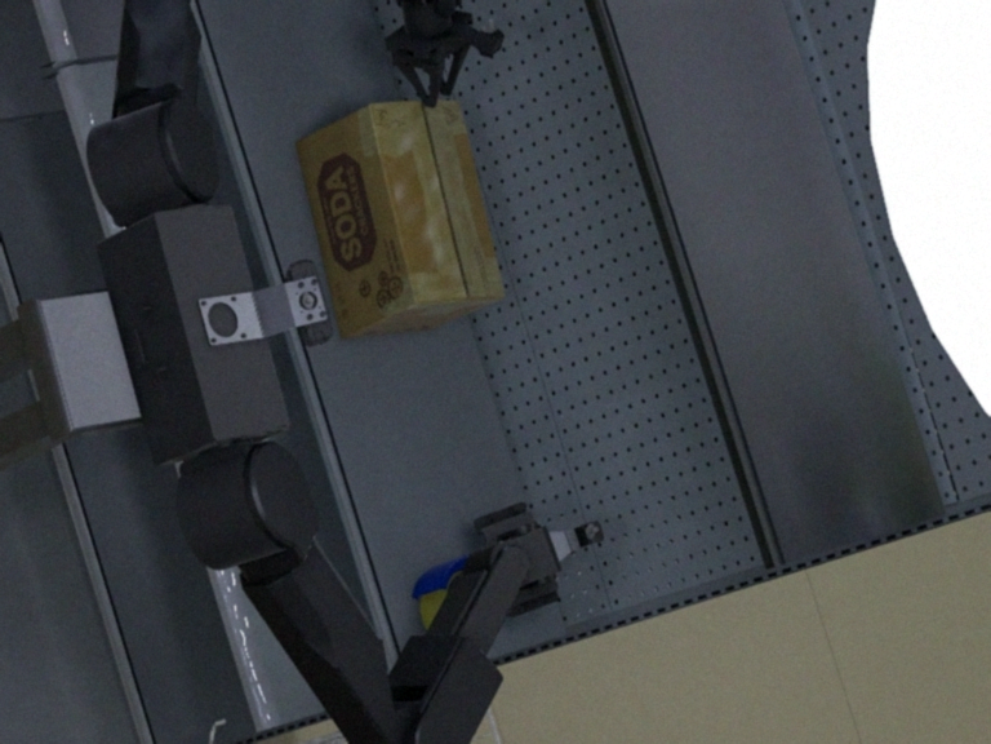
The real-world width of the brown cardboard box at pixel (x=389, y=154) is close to 21 centimeters.
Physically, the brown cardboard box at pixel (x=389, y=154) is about 30 centimeters in length.
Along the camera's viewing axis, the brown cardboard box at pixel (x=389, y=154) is 442 centimeters out.
